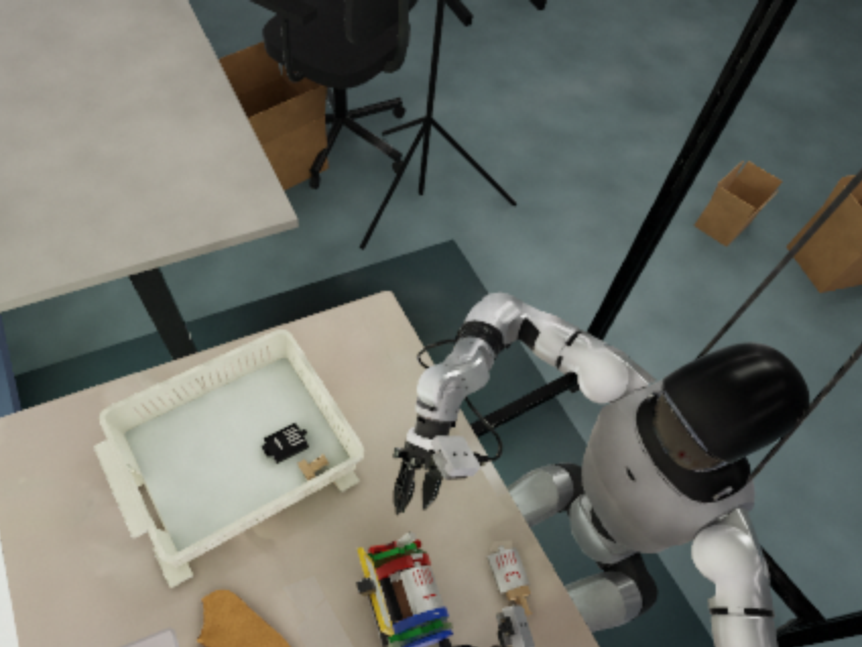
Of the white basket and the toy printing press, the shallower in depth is the toy printing press.
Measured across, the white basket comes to 0.359m.
